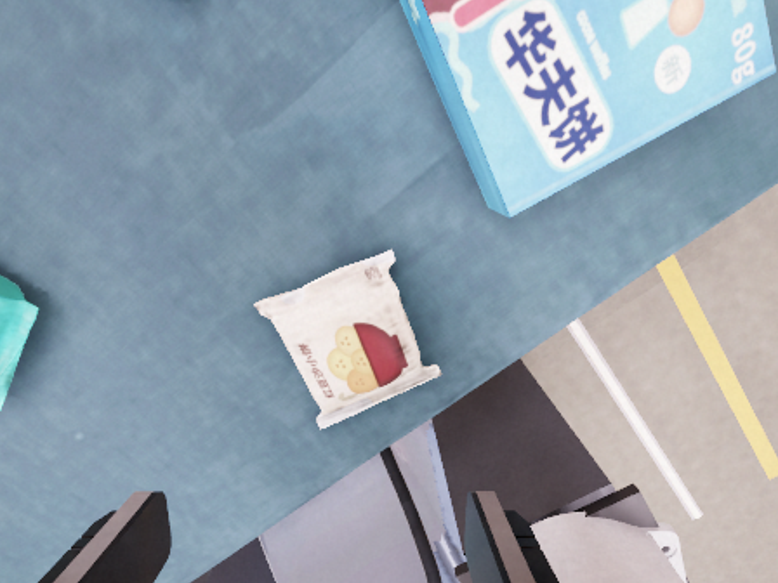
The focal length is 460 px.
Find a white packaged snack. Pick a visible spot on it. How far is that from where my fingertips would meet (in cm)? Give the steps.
Where the fingertips would meet: pixel (319, 507), depth ≈ 13.7 cm
White packaged snack: pixel (327, 325), depth ≈ 29.2 cm
Forward = object depth - fingertip depth = 29.2 - 13.7 = 15.5 cm
Right of the fingertips ≈ -1.3 cm
Down from the fingertips ≈ -6.3 cm
Straight-line distance = √(forward² + right² + down²) = √(15.5² + (-1.3)² + (-6.3)²) = 16.8 cm
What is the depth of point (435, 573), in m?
0.455
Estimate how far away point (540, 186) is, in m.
0.239
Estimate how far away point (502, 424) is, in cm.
52.0
